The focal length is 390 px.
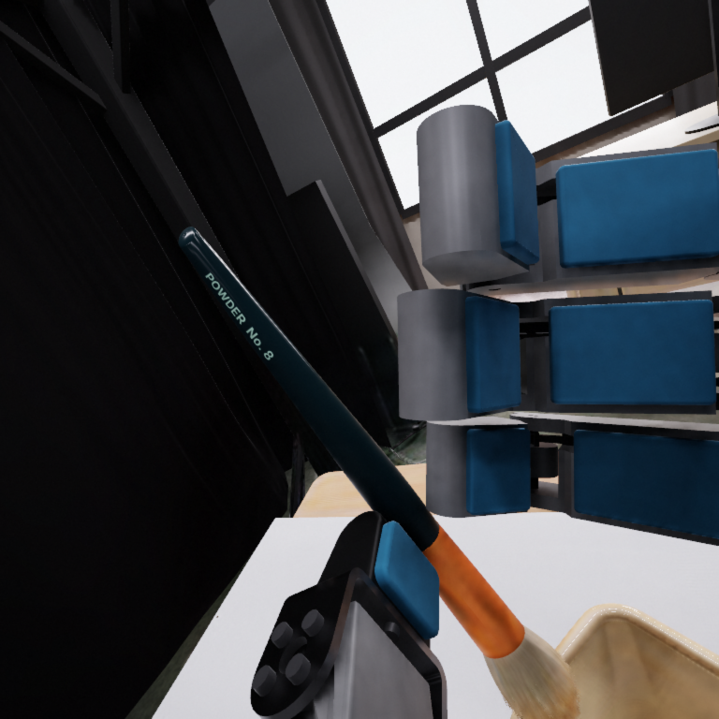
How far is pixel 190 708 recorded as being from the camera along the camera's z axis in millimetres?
330

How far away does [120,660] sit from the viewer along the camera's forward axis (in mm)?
916

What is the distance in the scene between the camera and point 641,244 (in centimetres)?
8.2

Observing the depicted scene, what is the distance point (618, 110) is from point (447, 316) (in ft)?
5.041

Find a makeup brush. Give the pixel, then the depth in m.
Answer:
(531,693), 0.115 m

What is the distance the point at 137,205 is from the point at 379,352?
0.976m

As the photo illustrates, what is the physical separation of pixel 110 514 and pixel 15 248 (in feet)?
2.111

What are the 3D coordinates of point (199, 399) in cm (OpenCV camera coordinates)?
(-47.7, 11.9, 117.0)

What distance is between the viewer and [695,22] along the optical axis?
3.421 ft

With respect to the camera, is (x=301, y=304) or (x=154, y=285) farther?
(x=301, y=304)

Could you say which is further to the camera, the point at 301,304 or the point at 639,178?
the point at 301,304

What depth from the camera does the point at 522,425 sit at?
0.109 m

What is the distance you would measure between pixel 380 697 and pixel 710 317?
9.7cm

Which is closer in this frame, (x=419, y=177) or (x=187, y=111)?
(x=419, y=177)

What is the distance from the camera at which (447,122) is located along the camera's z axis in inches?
2.58

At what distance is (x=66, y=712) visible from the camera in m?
0.834

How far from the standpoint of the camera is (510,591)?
304 millimetres

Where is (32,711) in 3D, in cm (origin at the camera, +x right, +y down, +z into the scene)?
(-66.0, 70.9, 79.0)
